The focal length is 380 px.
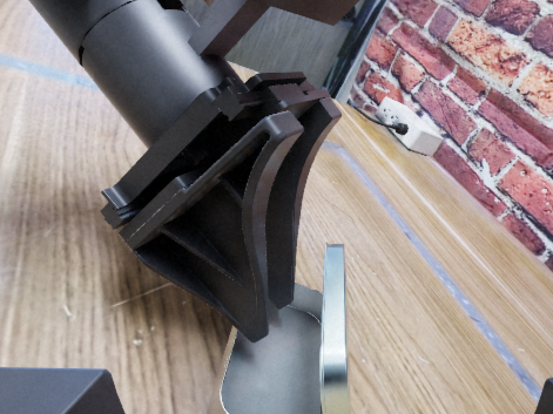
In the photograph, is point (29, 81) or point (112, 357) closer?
point (112, 357)

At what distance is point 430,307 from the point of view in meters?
0.328

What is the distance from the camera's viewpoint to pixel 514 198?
58.0 centimetres

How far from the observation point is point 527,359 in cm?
32.4

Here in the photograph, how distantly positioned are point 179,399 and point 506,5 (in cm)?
74.4

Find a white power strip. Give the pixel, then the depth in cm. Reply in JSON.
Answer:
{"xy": [400, 128], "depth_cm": 68.5}

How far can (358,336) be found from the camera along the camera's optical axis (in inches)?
10.61

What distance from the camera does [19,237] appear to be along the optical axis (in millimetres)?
235

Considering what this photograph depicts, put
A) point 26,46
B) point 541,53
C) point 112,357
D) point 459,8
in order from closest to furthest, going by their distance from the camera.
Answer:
point 112,357 < point 26,46 < point 541,53 < point 459,8

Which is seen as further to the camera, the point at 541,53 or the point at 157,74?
the point at 541,53

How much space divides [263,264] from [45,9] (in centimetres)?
14.8

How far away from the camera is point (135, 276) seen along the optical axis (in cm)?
24.2

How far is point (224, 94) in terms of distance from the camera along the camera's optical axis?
0.147 m

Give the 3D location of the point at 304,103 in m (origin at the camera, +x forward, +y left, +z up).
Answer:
(0.175, -0.014, 0.048)

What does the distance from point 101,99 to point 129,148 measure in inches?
3.08

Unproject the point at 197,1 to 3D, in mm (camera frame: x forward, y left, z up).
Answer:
(1648, 317, 865)

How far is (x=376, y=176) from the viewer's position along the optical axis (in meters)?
0.517

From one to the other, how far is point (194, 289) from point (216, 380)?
0.155 ft
